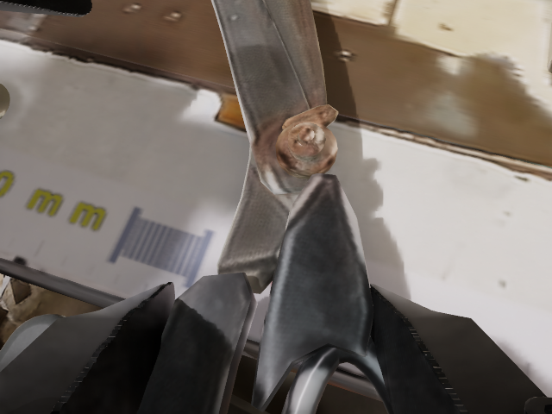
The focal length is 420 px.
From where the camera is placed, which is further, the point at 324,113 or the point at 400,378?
the point at 324,113

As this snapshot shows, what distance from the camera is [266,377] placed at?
0.09m

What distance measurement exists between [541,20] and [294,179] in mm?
140

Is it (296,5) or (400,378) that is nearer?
(400,378)

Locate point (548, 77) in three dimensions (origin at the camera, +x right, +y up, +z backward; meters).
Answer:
(0.106, 0.050, -0.164)

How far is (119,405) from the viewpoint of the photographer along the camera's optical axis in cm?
7.2

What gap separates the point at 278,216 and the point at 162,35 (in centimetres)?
10.9

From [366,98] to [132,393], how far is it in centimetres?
12.9

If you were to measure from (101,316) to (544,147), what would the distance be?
6.08 inches

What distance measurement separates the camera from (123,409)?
0.07 metres

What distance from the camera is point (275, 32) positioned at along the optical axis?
0.454 ft

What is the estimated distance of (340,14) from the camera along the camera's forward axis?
18.0cm

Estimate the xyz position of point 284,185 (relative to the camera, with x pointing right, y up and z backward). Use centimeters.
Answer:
(0.2, 0.6, -11.5)

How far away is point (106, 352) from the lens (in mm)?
67

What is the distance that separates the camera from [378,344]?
94mm

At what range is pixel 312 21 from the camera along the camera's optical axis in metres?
0.14

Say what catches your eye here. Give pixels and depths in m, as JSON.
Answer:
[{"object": "dark grey scissors", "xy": [310, 265], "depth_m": 0.103}]

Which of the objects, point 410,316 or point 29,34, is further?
point 29,34
